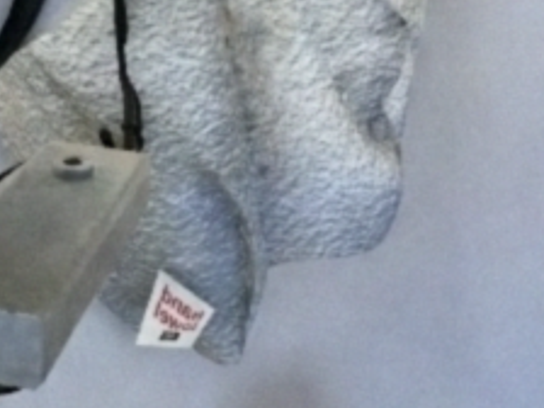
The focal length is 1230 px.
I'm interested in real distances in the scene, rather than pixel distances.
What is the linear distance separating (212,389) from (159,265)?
0.443ft

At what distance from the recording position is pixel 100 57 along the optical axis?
478mm

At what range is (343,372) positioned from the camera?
67.1 centimetres

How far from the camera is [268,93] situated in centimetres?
54.5

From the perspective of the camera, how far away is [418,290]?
66.4cm

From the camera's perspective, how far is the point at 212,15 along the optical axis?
1.565 feet

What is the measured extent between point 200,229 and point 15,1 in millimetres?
256

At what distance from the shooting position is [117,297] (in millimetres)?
599

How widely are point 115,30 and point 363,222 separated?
156 millimetres

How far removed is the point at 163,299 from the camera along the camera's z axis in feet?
1.76

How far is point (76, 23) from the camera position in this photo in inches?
18.83

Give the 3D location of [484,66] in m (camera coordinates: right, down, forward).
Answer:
(0.109, -0.070, 0.632)

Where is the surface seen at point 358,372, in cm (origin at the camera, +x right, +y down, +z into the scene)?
(4.7, 9.2, 67.2)

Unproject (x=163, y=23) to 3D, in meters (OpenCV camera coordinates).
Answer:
(-0.042, -0.070, 0.472)

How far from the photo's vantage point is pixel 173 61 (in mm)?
475
